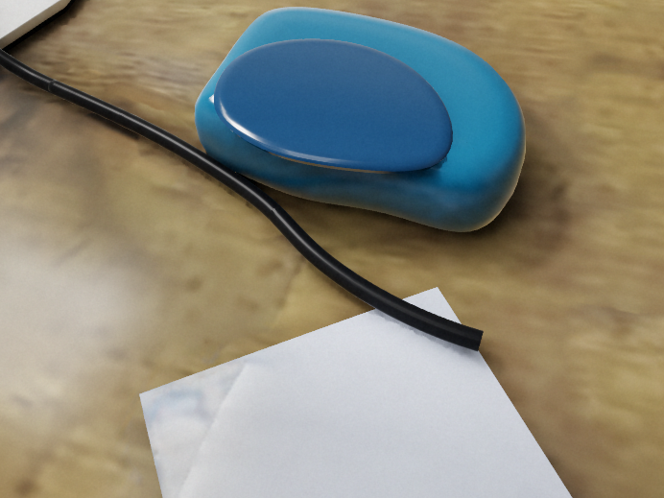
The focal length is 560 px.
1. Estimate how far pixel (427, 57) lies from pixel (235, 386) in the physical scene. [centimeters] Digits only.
11.8
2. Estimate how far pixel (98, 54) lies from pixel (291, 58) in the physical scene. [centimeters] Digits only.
10.1
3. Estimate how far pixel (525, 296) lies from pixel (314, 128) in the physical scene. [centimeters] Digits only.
7.7
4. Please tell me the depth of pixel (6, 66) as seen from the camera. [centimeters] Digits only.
22.0
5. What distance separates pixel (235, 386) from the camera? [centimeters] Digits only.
14.2
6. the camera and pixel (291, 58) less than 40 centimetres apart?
yes
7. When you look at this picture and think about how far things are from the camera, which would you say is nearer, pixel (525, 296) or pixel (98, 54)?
pixel (525, 296)
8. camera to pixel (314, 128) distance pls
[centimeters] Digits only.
16.1
